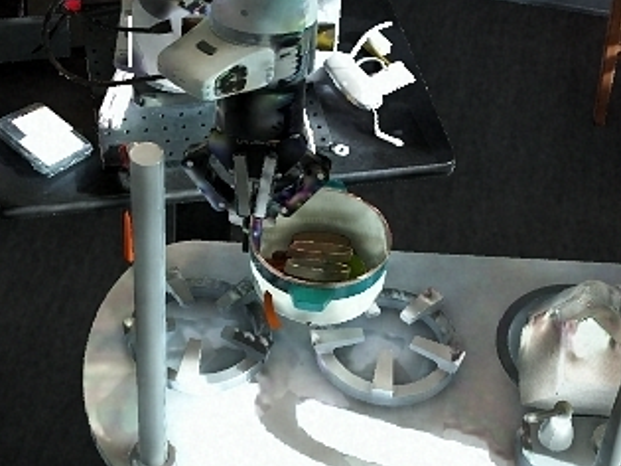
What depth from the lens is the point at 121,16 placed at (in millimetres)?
2004

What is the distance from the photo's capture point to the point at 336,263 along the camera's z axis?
1.280 metres

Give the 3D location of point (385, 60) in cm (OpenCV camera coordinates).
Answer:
(10.5, -24.2, 204.8)

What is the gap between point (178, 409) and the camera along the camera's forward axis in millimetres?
1276

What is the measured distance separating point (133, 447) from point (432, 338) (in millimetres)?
302

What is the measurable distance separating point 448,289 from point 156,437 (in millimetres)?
350

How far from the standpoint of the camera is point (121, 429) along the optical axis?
4.123ft

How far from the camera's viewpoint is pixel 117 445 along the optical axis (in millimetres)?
1245

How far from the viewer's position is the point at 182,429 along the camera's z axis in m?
1.262

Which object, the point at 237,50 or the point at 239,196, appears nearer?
the point at 237,50

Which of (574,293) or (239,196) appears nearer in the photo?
(239,196)

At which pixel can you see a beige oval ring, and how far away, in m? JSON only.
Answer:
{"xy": [336, 253], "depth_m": 1.286}

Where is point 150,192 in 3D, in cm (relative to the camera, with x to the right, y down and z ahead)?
(-10.9, -2.8, 99.3)

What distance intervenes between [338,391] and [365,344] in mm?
63

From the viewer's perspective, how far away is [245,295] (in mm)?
1343

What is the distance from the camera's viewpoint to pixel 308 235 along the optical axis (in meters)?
1.347

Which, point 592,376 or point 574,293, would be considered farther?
point 574,293

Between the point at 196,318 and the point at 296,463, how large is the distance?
183 mm
